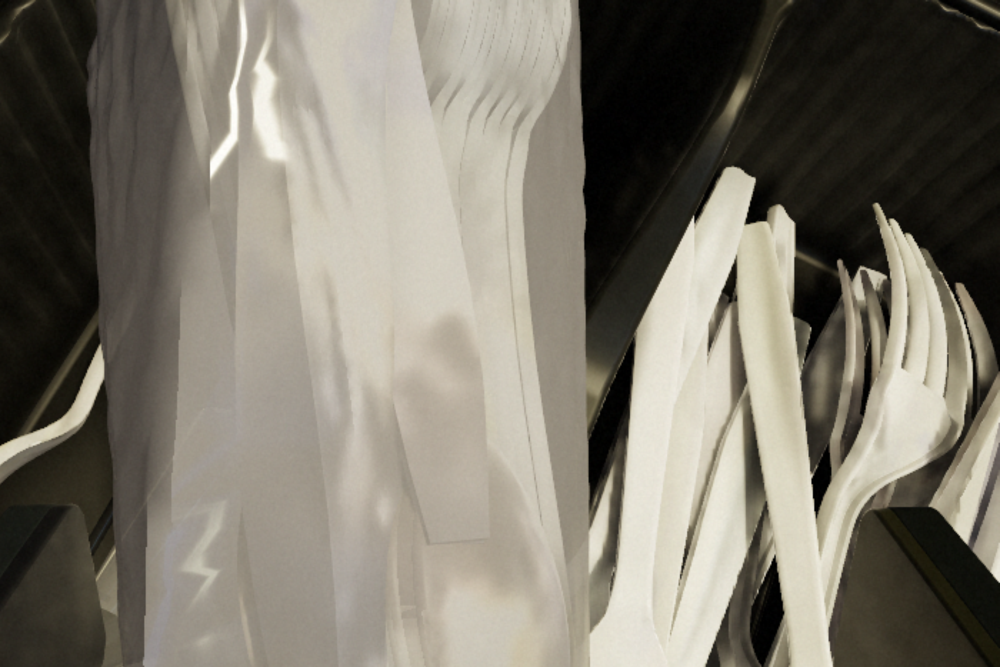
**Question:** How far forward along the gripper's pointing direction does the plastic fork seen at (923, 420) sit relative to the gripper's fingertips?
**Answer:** Roughly 7.5 centimetres.

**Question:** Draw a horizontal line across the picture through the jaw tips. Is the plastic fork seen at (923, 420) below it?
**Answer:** No.

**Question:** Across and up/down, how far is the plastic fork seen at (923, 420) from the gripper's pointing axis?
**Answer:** 9.0 centimetres right; 2.3 centimetres down.

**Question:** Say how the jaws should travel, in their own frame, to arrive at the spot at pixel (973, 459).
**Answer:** 9.8 centimetres right; 2.8 centimetres down; 6.9 centimetres forward.

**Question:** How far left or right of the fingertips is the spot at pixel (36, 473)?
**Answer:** 8.4 centimetres left.

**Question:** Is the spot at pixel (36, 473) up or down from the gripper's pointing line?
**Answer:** Down.

